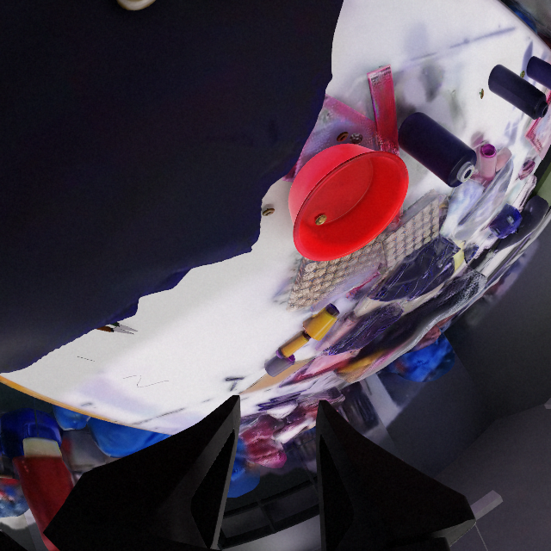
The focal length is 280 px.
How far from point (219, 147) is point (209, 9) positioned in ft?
0.267

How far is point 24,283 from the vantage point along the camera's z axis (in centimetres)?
11.3

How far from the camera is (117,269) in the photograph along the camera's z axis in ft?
0.565

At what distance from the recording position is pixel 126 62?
0.069 m

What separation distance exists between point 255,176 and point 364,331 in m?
0.720

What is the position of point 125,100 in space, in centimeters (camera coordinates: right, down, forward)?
(-5.8, -6.8, 8.1)

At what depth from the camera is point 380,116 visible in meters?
0.252

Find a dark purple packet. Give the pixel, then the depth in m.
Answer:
[416, 263], 0.528 m

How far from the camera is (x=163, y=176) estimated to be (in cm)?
13.3

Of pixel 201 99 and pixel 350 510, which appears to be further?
pixel 201 99

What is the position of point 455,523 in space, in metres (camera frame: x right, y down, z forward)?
(0.031, 0.043, 0.027)

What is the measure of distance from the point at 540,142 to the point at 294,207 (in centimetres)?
82.1

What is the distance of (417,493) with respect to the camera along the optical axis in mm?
37

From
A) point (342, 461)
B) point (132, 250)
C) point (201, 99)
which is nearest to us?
point (342, 461)

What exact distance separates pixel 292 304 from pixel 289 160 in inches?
13.06

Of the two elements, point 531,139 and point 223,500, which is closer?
point 223,500

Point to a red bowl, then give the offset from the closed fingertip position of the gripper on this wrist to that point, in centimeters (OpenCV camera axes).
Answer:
(353, 197), offset (10.1, -15.9, 23.9)

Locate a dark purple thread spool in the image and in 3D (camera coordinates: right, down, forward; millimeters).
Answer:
[448, 147], at (185, -137, 234)

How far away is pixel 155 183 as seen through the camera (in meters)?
0.133

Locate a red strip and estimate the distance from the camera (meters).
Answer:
[384, 85], 0.220 meters

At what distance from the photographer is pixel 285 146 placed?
175 mm
